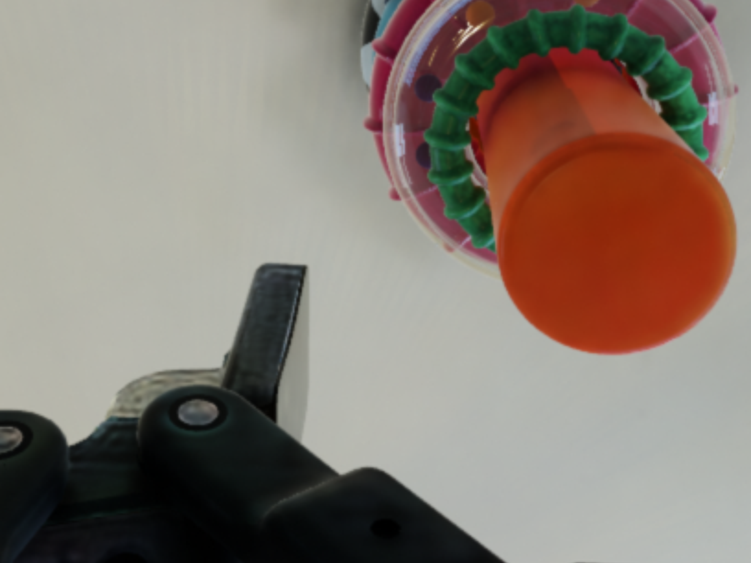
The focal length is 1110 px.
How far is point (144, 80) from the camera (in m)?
0.387
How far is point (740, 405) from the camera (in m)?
0.406
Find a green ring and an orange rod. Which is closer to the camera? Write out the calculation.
Green ring: at (604, 39), depth: about 24.1 cm
Orange rod: at (580, 183), depth: about 18.6 cm
Compare the depths: 18.6 < 24.1
Closer to the camera: orange rod
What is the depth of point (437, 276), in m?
0.400
